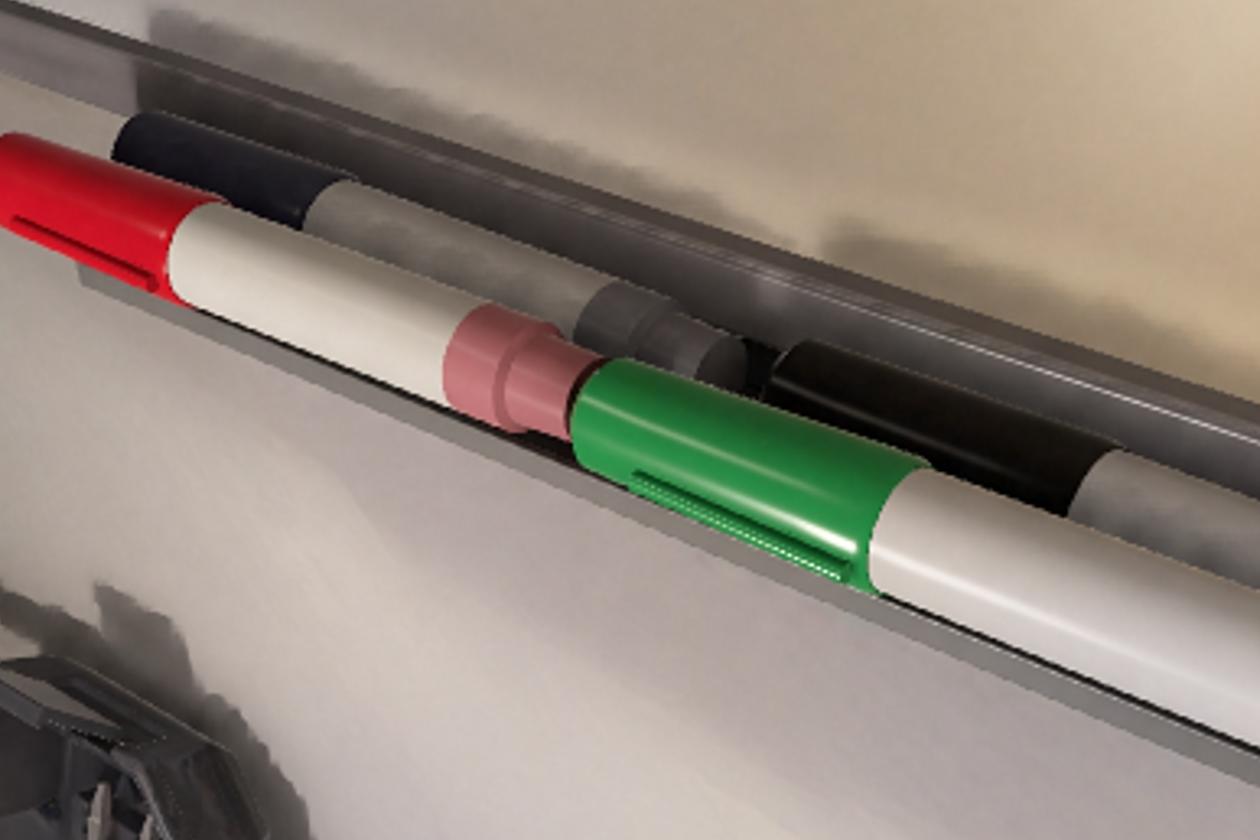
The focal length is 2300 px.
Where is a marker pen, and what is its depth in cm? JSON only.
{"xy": [151, 229], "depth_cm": 35.8}
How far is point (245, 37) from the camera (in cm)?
38.6
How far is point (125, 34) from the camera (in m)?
0.409
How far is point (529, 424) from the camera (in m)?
0.325
